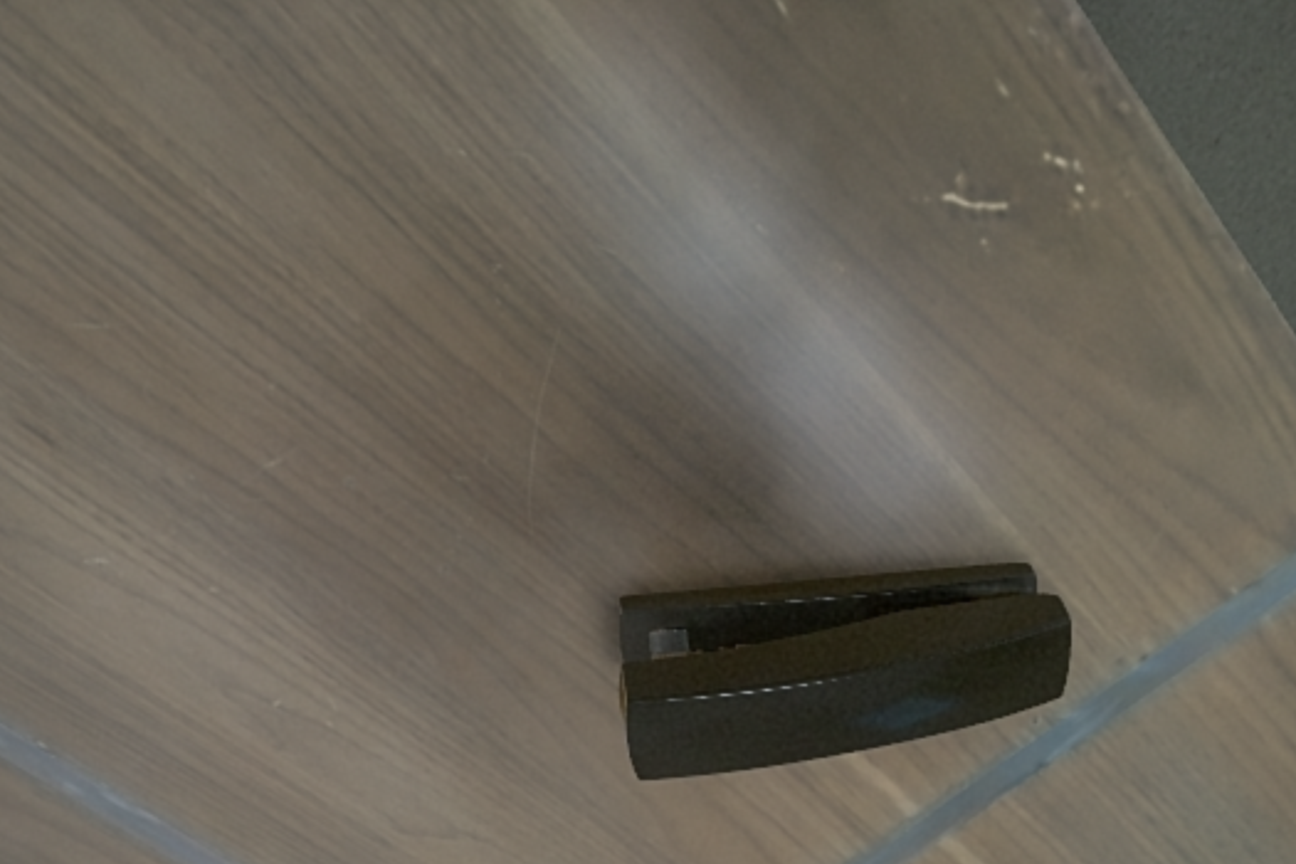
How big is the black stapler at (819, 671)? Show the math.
True size ≈ 14.3 cm
Endpoints: (619, 689), (1071, 650)
Size in pixels = √((1071 - 619)² + (689 - 650)²) = 454 px
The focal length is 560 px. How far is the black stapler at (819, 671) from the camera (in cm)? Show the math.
Depth = focal length · true size / size in pixels = 560 · 14.3 / 454 = 17.6 cm
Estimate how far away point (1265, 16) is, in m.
0.89
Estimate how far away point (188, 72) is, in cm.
16.5
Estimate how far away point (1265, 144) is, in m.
0.94
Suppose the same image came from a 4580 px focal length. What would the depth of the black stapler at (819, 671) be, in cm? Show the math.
Depth = focal length · true size / size in pixels = 4580 · 14.3 / 454 = 144.3 cm
